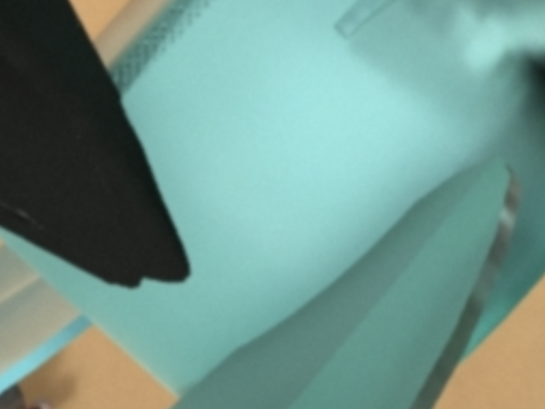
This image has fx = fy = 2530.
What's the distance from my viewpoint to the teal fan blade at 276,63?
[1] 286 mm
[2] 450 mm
1
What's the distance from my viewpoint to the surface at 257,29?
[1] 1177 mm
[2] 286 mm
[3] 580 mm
2
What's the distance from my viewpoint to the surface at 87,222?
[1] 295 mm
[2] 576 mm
1
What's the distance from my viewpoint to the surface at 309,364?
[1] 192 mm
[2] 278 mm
2
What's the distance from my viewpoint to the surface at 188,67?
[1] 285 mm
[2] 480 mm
1
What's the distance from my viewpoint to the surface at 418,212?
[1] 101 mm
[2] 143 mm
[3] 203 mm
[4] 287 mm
4
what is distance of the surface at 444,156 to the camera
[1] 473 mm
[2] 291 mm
2
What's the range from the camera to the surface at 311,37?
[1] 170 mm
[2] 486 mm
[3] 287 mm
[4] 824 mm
3
